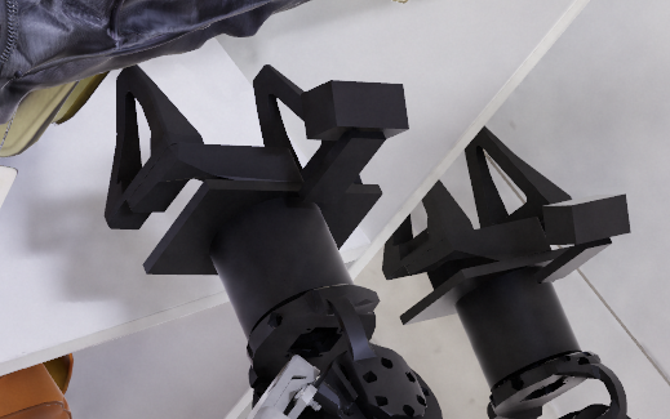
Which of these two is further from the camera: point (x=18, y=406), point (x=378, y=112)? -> Point (x=18, y=406).
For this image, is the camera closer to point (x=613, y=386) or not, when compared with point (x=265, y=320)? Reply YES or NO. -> NO.
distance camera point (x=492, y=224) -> Around 2.32 m.
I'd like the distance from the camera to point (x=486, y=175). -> Around 2.32 m.
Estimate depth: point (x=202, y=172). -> Around 1.86 m.
